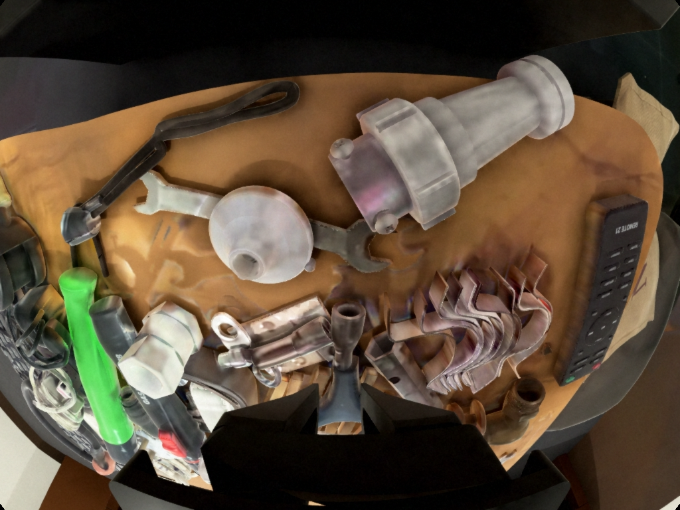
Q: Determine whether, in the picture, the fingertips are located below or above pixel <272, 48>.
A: below
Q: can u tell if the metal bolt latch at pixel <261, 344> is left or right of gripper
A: left
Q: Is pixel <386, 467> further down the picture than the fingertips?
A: yep
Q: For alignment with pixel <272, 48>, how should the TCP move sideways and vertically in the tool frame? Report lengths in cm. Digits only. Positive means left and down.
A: (+7.9, -30.1)
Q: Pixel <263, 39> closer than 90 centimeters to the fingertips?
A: yep
